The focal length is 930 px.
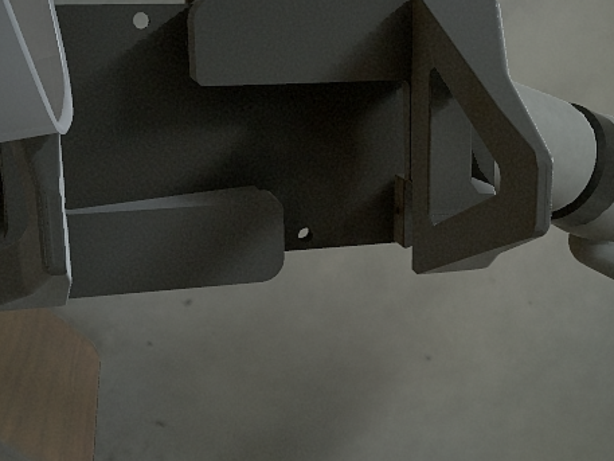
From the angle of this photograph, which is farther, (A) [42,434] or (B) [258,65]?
(A) [42,434]

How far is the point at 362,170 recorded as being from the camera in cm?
25.0

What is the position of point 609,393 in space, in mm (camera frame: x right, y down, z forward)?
(298, 161, 906)

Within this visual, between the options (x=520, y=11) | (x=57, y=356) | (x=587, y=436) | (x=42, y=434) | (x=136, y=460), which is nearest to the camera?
(x=42, y=434)

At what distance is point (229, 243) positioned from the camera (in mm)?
224

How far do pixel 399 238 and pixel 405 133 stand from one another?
0.033 m

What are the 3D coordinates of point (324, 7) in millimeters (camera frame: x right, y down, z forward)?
(4, -52, 216)

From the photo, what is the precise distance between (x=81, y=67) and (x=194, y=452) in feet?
2.167

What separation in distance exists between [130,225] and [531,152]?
10.0 cm

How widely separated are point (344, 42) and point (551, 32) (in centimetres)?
60.6

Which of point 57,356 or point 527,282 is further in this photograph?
point 527,282

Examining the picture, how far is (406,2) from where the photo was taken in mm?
220

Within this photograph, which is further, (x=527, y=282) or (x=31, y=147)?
(x=527, y=282)

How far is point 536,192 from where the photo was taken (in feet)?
0.514

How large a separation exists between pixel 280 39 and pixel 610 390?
30.78 inches

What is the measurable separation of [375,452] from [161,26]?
27.77 inches

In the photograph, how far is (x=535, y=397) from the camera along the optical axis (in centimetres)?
89.2

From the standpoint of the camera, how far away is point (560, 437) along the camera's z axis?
912mm

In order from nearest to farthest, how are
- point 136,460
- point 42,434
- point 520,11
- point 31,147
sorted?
point 31,147 → point 42,434 → point 520,11 → point 136,460

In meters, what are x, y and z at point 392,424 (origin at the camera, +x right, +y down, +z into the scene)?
(0.081, 0.182, 0.871)

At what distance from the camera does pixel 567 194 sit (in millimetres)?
459

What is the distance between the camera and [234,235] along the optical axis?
0.734ft

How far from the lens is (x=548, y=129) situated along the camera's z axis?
0.437m
